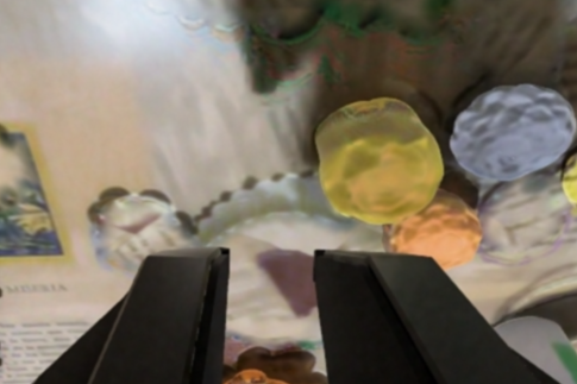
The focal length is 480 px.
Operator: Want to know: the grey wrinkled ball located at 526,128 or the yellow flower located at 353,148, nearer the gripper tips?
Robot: The yellow flower is closer.
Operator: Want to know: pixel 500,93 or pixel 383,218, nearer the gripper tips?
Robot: Pixel 383,218 is closer.
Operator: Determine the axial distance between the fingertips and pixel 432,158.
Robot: Close to 30 millimeters.
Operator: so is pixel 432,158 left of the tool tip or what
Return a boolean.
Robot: False
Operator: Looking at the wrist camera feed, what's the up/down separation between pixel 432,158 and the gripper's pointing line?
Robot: Nudge it 10 millimeters up.
